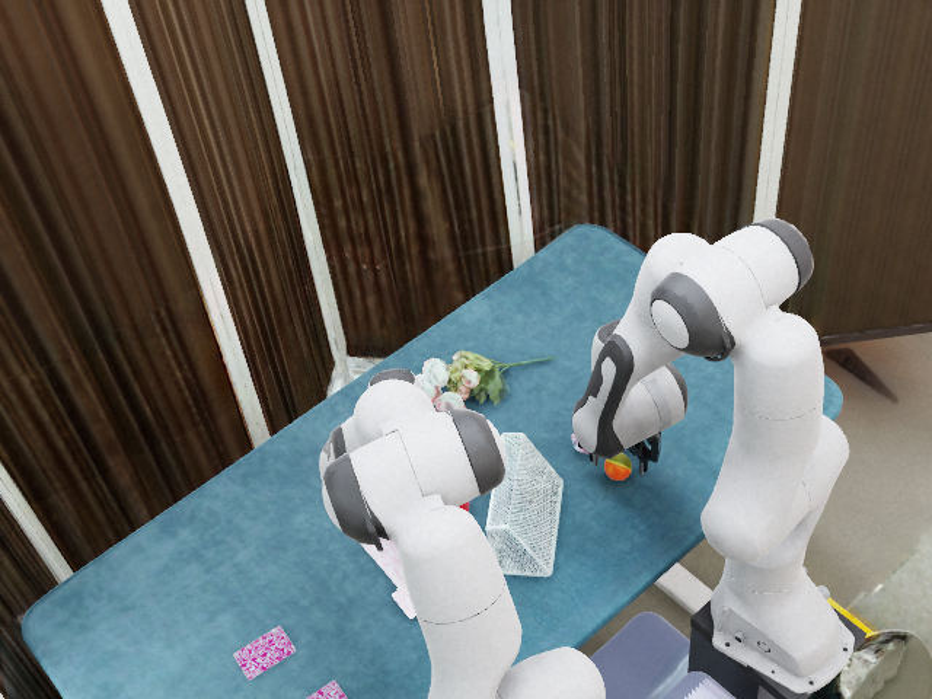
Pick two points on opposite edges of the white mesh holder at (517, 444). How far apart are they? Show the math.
Actual size ≈ 22.2 cm
Edges: (516, 575), (532, 444)
Size in pixels = √((532 - 516)² + (575 - 444)²) = 132 px
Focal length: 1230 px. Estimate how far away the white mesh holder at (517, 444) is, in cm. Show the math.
Distance from the camera = focal length · actual size / size in pixels = 1230 · 22.2 / 132 = 206.9 cm
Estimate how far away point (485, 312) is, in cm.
245.0
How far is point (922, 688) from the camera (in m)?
2.513
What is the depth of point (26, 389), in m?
2.240
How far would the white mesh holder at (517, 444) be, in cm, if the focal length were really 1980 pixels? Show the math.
Distance from the camera = focal length · actual size / size in pixels = 1980 · 22.2 / 132 = 333.0 cm
